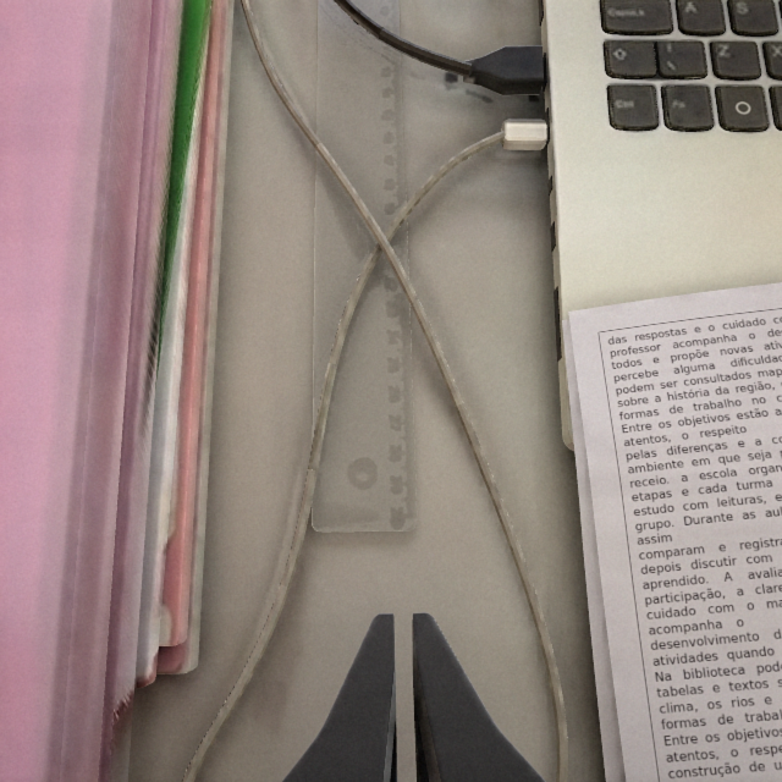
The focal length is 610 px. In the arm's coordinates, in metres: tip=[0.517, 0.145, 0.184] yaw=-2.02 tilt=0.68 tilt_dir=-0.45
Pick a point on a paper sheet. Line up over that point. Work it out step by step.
Paper sheet: pixel (607, 709)
Spot straight below the gripper: (400, 605)
Error right in the picture ≈ 0.057 m
Error up in the picture ≈ -0.028 m
Picture right, in the arm's axes = (cos(yaw), sin(yaw)) = (cos(-2.02), sin(-2.02)) = (-0.434, -0.901)
Picture up, in the arm's axes = (-sin(yaw), cos(yaw)) = (0.901, -0.434)
Move = error right * picture right + error up * picture up = 0.057 * (-0.434, -0.901) + (-0.028) * (0.901, -0.434) = (-0.050, -0.039) m
New position = tip + move = (0.517, 0.145) + (-0.050, -0.039) = (0.467, 0.106) m
Distance to move = sqrt((-0.050)^2 + (-0.039)^2) = 0.063 m
Lined up already (within 0.02 m)? 0.063 >= 0.02, so no
